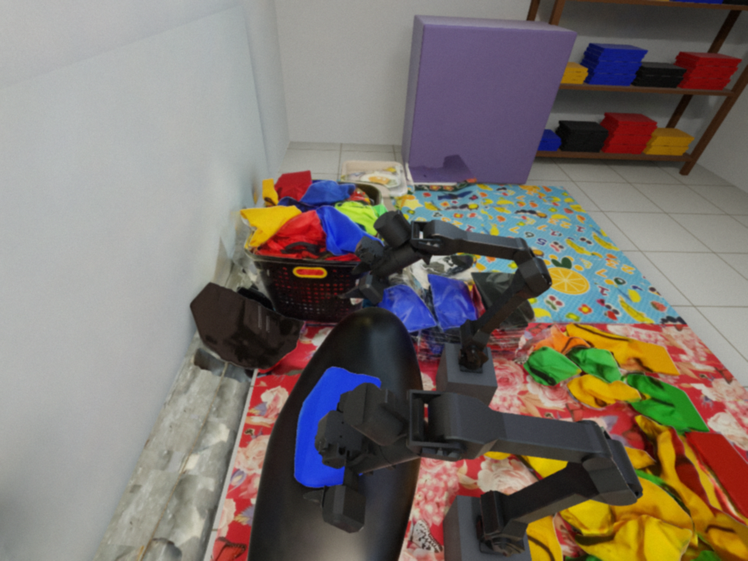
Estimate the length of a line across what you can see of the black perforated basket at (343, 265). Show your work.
Real span: about 38.8 cm
Edge pixels: (256, 269), (363, 301)
Span in pixels = sqrt((363 - 256)^2 + (301 - 269)^2) = 112 px
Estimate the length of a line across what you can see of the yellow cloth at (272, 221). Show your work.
Real span: about 17.5 cm
Edge pixels: (249, 227), (301, 214)
Span in pixels = sqrt((301 - 249)^2 + (227 - 214)^2) = 54 px
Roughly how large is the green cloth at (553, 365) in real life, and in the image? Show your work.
Real span: about 12.9 cm
Edge pixels: (539, 383), (562, 354)
Span in pixels = sqrt((562 - 539)^2 + (383 - 354)^2) = 37 px
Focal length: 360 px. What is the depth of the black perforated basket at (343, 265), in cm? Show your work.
Distance = focal length * real span / span in pixels = 360 * 38.8 / 112 = 124.7 cm
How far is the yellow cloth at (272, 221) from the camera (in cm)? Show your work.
Distance = focal length * real span / span in pixels = 360 * 17.5 / 54 = 116.7 cm
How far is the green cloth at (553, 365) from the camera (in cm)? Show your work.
Distance = focal length * real span / span in pixels = 360 * 12.9 / 37 = 125.5 cm
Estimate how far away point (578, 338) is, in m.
1.32
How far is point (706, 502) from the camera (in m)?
0.88
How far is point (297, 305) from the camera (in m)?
1.32
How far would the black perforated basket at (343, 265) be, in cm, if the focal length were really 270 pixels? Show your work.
Distance = focal length * real span / span in pixels = 270 * 38.8 / 112 = 93.5 cm
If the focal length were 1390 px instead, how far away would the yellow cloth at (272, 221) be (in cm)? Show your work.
Distance = focal length * real span / span in pixels = 1390 * 17.5 / 54 = 450.5 cm
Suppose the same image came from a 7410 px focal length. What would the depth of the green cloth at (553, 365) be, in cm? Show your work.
Distance = focal length * real span / span in pixels = 7410 * 12.9 / 37 = 2583.5 cm
